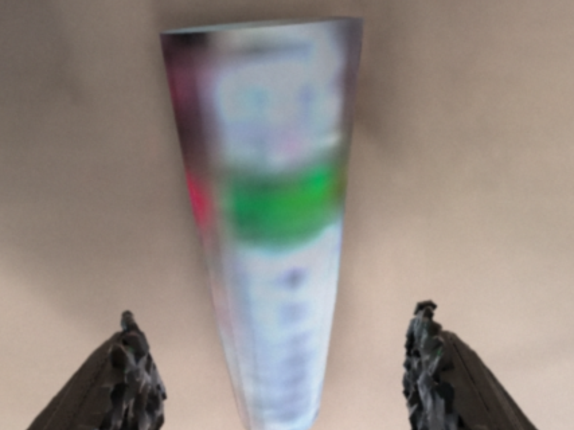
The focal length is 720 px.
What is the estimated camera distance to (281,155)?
0.096 meters

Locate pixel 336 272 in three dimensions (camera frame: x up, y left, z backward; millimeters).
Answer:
(-9, -8, -114)

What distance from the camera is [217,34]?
0.084 m

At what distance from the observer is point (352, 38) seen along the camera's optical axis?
0.088 meters

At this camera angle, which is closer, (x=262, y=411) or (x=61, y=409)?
(x=61, y=409)

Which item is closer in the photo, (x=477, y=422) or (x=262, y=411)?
(x=477, y=422)

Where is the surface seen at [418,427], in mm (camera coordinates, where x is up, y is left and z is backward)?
(-27, -16, -91)

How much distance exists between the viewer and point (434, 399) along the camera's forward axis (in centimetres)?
8.3

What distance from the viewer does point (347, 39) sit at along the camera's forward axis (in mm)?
87

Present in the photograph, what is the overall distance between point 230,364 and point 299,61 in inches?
2.33

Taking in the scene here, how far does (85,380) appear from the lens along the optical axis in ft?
0.254

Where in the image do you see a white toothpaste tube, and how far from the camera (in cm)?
[282, 121], 9.3 cm

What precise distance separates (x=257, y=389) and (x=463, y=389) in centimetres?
5.8

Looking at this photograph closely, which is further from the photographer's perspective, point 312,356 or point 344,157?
point 312,356

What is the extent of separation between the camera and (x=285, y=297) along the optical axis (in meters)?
0.112

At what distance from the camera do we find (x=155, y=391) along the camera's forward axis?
94mm

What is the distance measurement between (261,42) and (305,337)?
2.09 inches
